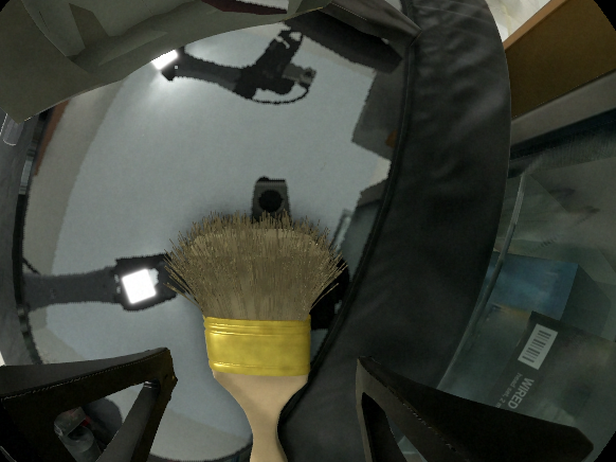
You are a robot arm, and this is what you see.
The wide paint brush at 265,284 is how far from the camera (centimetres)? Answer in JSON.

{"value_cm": 10}

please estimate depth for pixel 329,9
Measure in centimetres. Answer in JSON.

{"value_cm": 10}

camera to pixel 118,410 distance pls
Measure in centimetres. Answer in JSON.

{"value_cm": 12}

